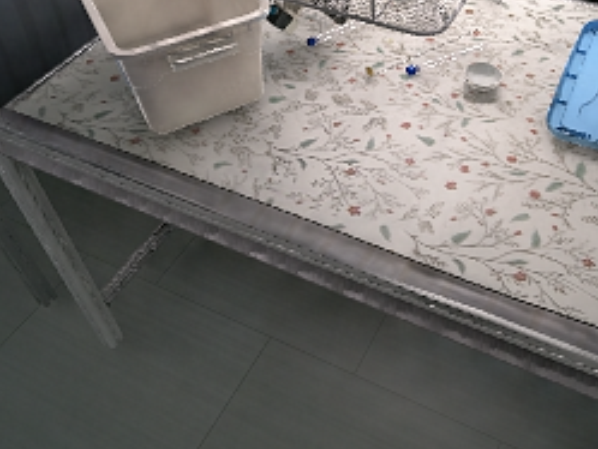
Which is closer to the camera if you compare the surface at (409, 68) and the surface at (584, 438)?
surface at (409, 68)

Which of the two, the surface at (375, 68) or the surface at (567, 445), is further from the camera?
surface at (567, 445)

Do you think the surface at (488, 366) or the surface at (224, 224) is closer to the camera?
surface at (224, 224)

